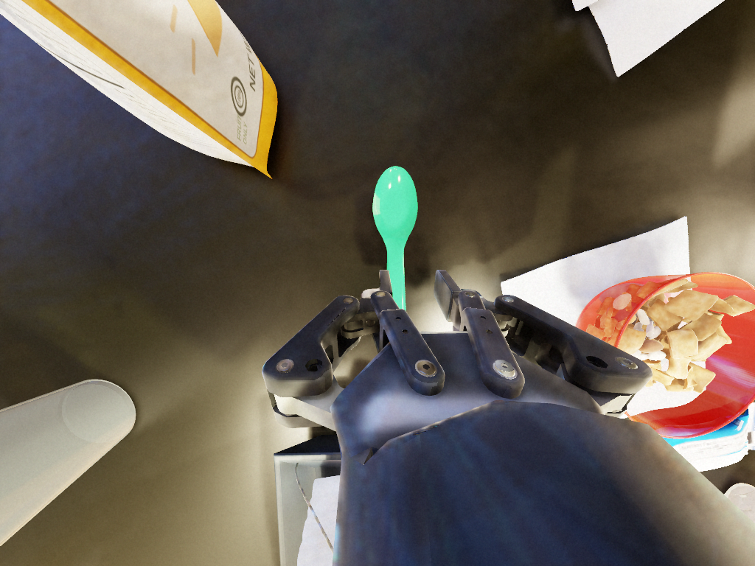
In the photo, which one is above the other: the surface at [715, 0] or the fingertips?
the surface at [715, 0]
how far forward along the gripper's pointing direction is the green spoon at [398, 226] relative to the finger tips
0.024 meters
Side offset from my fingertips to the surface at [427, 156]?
right by 0.013 meters
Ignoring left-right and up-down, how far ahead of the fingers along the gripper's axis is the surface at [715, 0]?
0.080 meters
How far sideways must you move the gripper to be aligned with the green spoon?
left by 0.009 meters
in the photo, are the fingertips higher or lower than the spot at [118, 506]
higher
